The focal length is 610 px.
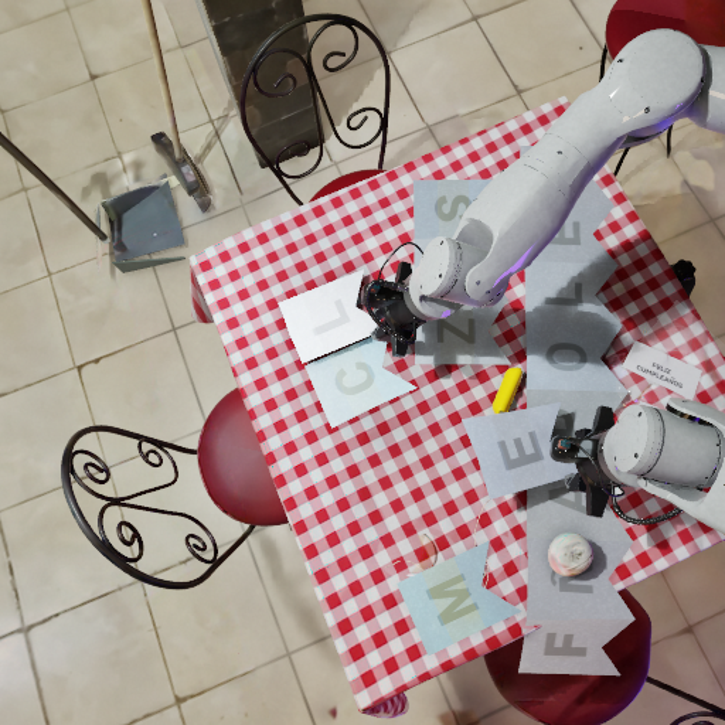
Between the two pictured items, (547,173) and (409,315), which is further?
(409,315)

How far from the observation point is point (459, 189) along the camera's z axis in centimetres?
110.5

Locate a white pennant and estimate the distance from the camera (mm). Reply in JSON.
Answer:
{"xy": [337, 323], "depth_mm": 1029}

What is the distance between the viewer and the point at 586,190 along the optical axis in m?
1.094

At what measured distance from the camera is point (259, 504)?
1239mm

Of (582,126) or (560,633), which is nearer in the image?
(582,126)

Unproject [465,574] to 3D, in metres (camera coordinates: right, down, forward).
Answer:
(0.157, 0.324, 0.936)

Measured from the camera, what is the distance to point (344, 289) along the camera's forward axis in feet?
3.424

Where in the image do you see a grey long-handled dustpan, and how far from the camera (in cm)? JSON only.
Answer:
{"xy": [145, 207], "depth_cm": 200.6}

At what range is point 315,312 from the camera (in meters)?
1.037

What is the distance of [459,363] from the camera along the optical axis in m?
1.023

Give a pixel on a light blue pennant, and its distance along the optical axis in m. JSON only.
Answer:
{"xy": [360, 383], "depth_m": 1.021}

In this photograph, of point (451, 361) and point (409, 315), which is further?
point (451, 361)

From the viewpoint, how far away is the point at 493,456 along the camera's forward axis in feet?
2.993

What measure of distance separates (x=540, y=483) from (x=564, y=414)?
0.137 m

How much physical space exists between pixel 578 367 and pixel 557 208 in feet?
1.166

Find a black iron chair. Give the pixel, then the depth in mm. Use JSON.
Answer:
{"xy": [356, 174], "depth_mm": 1430}

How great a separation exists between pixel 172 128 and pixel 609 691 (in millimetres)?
1777

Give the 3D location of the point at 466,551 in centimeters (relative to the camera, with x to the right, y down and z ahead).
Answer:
(16.0, 29.1, 94.4)

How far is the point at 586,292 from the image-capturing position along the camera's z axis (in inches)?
41.13

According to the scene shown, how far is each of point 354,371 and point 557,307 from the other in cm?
36.0
